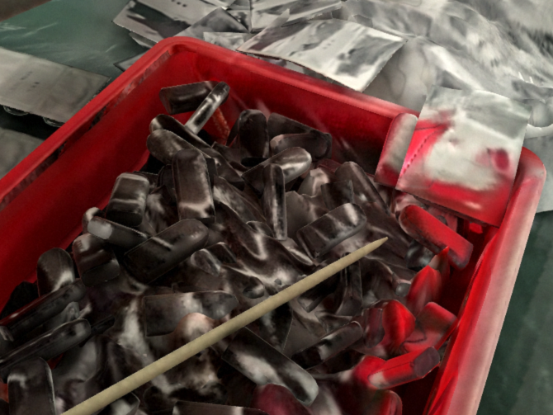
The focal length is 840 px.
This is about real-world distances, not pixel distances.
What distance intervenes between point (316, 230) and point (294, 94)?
4.18 inches

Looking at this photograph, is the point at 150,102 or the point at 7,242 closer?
the point at 7,242

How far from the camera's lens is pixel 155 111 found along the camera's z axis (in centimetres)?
53.2

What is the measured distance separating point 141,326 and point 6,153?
0.608ft

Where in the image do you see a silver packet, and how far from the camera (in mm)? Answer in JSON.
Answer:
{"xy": [50, 89], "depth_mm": 563}

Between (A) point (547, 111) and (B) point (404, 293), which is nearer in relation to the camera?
(B) point (404, 293)

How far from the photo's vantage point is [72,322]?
381mm

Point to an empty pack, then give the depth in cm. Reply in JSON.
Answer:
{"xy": [476, 181], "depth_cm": 46.6}

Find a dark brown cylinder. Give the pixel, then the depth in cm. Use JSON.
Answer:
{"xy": [189, 190], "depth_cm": 42.8}

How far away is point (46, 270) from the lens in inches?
15.77

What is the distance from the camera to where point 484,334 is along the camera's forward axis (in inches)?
14.95

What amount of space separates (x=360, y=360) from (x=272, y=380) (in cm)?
4.4

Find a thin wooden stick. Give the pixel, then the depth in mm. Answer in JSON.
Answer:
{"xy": [143, 374], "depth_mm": 349}

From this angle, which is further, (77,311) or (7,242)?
(7,242)

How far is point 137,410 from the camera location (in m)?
0.361

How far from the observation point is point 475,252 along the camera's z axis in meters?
0.496

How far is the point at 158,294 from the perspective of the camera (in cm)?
39.1

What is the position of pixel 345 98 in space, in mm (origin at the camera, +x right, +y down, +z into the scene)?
(42, -66, 510)

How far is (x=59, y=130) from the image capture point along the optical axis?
45.4cm

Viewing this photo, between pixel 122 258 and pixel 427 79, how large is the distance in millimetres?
245

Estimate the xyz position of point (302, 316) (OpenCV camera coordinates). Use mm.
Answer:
(13, 54, 419)
